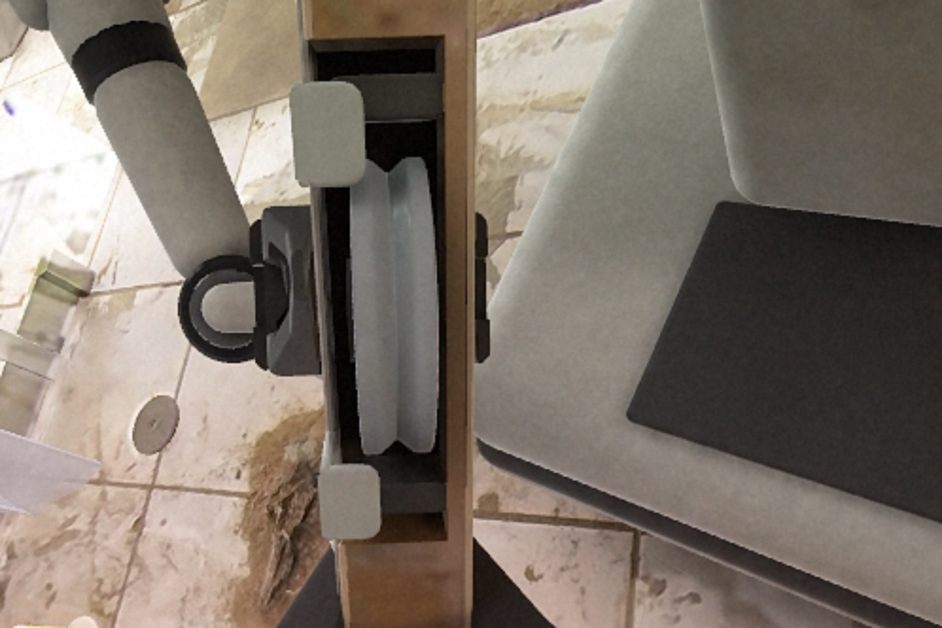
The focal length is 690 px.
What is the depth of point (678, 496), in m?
0.395
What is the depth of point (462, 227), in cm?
6.7
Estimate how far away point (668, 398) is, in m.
0.395
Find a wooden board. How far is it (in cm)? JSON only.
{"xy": [388, 256], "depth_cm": 6.1}
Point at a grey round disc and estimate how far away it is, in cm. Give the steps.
Position in the image: (157, 411)
Edges: (141, 453), (170, 396)
Apparent size = √((170 - 141)² + (453 - 396)²) = 64 px
Real size ≈ 8.4 cm
Depth = focal length · real size / apparent size = 690 · 8.4 / 64 = 90.6 cm
